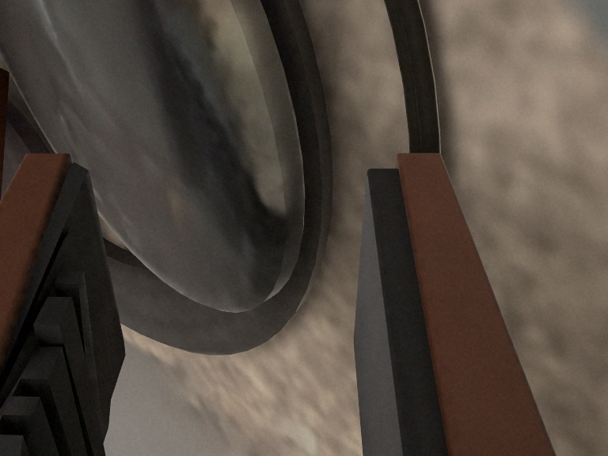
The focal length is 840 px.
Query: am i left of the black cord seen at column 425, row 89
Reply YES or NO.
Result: YES
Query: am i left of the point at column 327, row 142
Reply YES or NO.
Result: YES
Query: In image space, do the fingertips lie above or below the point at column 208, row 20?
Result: below
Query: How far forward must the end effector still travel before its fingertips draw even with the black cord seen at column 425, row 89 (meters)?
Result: 0.016 m
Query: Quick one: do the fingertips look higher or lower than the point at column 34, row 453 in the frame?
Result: higher
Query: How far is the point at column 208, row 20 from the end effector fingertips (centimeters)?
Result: 2.5 cm
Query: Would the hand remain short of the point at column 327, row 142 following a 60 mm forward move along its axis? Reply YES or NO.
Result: NO
